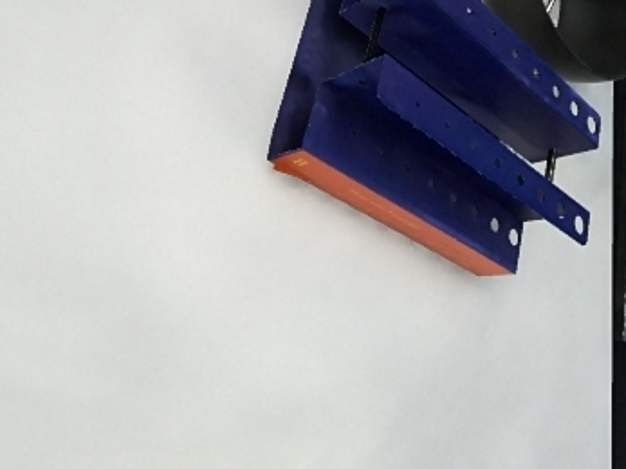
- depth from camera for the point at [92, 282]
I need it in cm.
- It's 27.7 centimetres away.
- Which of the point at [495, 312] and the point at [161, 195] is the camera farther from?
- The point at [495, 312], by depth.
- Checking: how far is the point at [515, 64] from the point at [161, 195]? I need it in cm.
- Roughly 20.9 centimetres in a straight line.
- The point at [152, 399] or the point at [515, 64], farther from camera?
- The farther one is the point at [515, 64].
- The point at [8, 141] or the point at [498, 343], farther from camera?
- The point at [498, 343] is deeper.
- Kindly provide the distance between the point at [8, 141] and the point at [498, 343]. I need it in cm.
- I'd say 34.3 centimetres.
